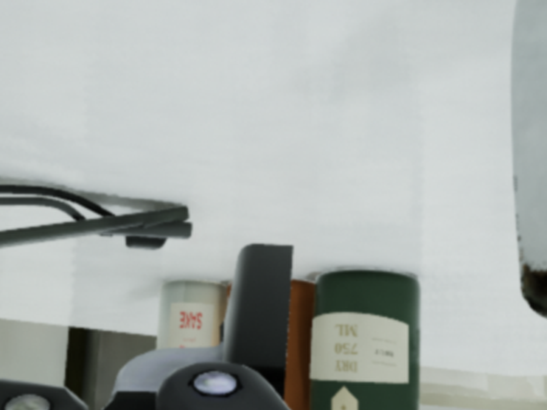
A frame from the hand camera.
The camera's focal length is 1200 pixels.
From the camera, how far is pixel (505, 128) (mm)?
539mm or so.
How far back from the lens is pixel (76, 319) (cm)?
Roughly 140.9cm.
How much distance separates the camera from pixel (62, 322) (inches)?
Pixel (62, 322) sits about 57.1in away.
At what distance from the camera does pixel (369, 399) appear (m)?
It's 0.916m away.
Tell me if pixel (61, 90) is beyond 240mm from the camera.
yes
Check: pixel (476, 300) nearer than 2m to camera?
yes
